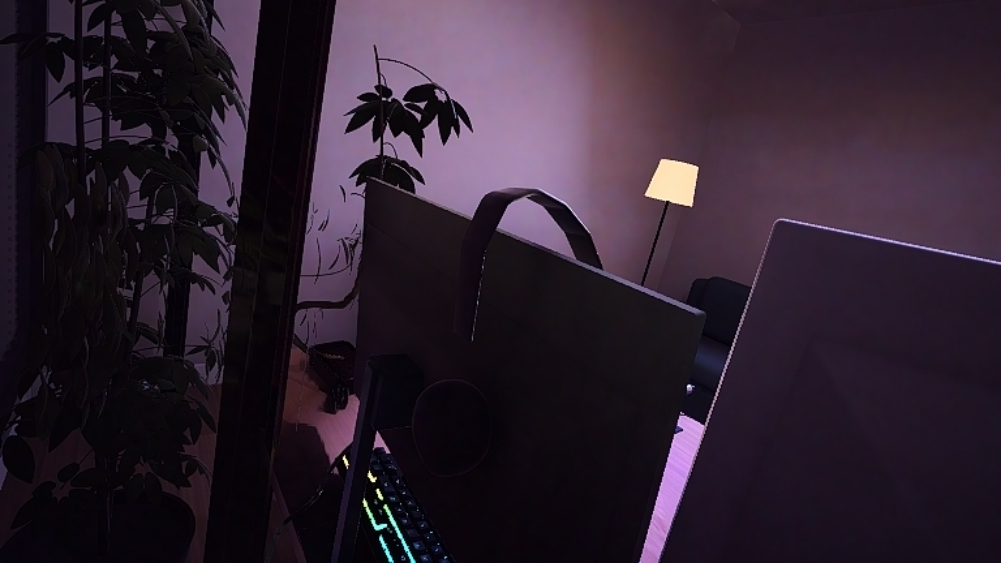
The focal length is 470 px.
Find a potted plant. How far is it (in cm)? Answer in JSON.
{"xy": [409, 121], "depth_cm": 87.1}
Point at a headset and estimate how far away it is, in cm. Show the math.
Pixel: (447, 451)
Opposite edges: (451, 379), (451, 476)
Size in the image = 476 - 379 = 97 px
Actual size ≈ 7.0 cm
Depth = focal length * actual size / size in the image = 470 * 7.0 / 97 = 33.9 cm
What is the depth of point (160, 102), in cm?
100.9
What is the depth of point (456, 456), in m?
0.331
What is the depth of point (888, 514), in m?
0.193
